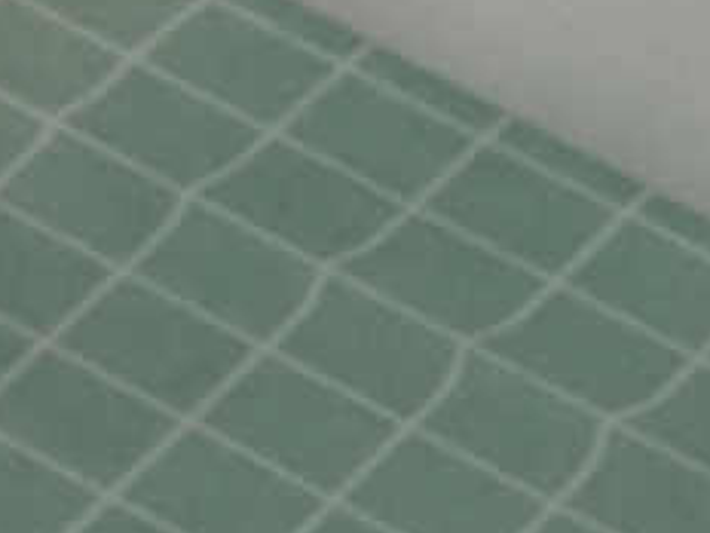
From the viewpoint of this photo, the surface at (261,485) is two hundred four centimetres away.
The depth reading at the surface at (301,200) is two hundred thirteen centimetres.
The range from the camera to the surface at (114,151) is two hundred thirteen centimetres.
